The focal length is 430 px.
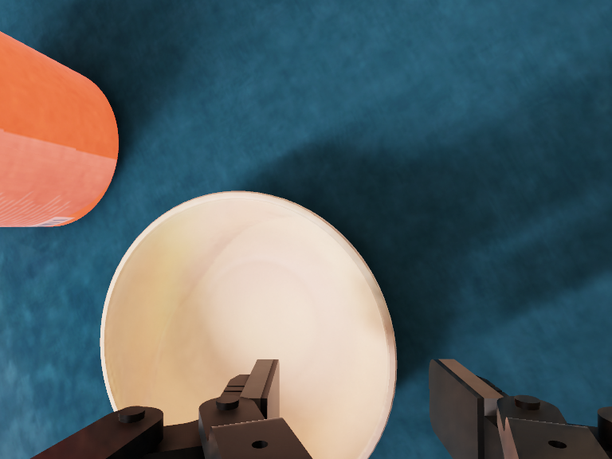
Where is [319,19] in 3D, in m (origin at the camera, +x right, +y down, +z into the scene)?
(0.006, -0.098, 0.201)

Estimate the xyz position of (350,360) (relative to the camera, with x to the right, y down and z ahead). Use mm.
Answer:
(18, 55, 180)

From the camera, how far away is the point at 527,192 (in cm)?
17.6

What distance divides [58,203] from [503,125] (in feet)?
0.684

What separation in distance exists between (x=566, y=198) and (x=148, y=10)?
0.220 meters

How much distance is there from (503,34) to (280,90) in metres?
0.099

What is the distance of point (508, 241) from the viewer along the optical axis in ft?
0.582

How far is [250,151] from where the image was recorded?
0.210 m

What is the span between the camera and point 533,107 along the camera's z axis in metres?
0.175

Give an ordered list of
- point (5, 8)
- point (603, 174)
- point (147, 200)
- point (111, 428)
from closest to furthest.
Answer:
point (111, 428)
point (603, 174)
point (147, 200)
point (5, 8)

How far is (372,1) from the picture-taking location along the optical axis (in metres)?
0.194

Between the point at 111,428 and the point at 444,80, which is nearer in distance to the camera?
the point at 111,428

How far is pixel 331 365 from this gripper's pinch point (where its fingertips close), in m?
0.056

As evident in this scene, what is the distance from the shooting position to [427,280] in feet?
0.611

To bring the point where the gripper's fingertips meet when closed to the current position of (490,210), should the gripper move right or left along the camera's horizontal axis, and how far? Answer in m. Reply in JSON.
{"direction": "right", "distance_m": 0.062}

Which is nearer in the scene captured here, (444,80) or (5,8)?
(444,80)

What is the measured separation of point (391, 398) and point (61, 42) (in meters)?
0.252

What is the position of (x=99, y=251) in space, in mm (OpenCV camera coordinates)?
(-112, 12, 234)

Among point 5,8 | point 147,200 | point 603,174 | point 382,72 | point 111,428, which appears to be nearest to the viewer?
point 111,428

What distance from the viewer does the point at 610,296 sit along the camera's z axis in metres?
0.167

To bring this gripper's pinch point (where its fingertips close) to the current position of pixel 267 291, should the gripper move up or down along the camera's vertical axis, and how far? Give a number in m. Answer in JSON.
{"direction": "up", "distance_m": 0.022}

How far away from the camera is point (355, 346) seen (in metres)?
0.178

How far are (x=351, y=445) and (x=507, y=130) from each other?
13.8 centimetres

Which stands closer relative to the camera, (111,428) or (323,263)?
(111,428)

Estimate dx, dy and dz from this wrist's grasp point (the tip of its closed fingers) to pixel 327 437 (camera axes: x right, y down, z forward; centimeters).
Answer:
(-0.7, 3.0, 3.5)

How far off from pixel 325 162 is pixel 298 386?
103 millimetres

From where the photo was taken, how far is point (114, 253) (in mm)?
231
